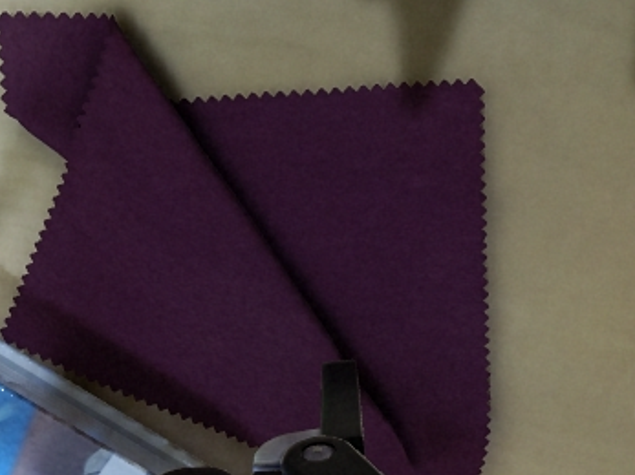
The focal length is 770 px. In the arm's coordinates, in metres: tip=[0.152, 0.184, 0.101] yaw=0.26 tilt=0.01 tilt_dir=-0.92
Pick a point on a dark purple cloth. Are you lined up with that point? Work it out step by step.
Dark purple cloth: at (366, 216)
Going straight down, the gripper lands at: (443, 272)
Error right in the image ≈ -0.023 m
Error up in the image ≈ 0.021 m
Image right, in the arm's axes = (cos(yaw), sin(yaw)) = (cos(0.26), sin(0.26)) = (0.966, 0.257)
Image up, in the arm's axes = (-sin(yaw), cos(yaw)) = (-0.257, 0.966)
Move = error right * image right + error up * image up = -0.023 * (0.966, 0.257) + 0.021 * (-0.257, 0.966) = (-0.028, 0.014) m
Goal = tip + move = (0.152, 0.184) + (-0.028, 0.014) = (0.124, 0.198) m
Distance to move = sqrt((-0.028)^2 + 0.014^2) = 0.031 m
Lined up (within 0.02 m)? 0.031 >= 0.02, so no
